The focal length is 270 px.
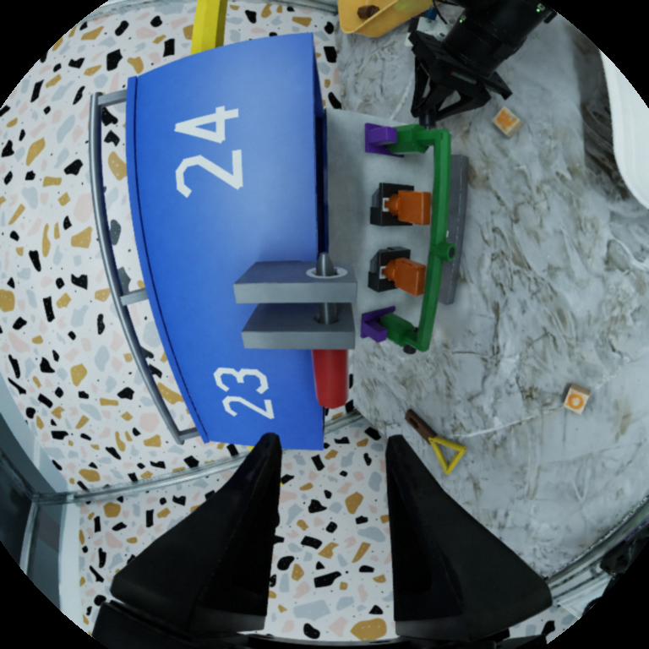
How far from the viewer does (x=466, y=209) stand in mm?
314

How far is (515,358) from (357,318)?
0.23 metres

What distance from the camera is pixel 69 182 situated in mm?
297

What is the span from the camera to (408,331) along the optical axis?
27.5cm

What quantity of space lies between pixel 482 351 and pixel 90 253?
28.02 inches

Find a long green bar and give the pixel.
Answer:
(416, 139)

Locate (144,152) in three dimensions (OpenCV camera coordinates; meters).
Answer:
(-0.089, -0.085, 0.093)

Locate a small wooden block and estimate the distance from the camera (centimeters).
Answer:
(575,398), 20.8 centimeters

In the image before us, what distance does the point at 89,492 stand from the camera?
455 mm

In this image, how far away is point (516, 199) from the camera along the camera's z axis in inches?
9.55

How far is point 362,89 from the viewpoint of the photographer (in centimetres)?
39.4

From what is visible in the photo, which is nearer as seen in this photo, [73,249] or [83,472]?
[73,249]

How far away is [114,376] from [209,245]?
55.0 cm

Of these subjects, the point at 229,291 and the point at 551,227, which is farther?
the point at 551,227

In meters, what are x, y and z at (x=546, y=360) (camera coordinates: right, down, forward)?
(0.279, 0.045, 0.255)

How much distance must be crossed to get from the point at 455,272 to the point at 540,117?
0.826 ft

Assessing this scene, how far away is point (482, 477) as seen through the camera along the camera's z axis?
37.4 cm

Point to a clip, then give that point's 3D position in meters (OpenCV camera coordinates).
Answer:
[377,132], at (0.047, -0.169, 0.192)

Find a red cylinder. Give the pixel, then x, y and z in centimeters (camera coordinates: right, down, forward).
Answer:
(332,379), at (0.4, 2.4, 11.9)

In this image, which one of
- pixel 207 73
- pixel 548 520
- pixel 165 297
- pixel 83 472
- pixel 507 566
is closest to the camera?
pixel 507 566

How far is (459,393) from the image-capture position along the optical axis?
0.41 meters
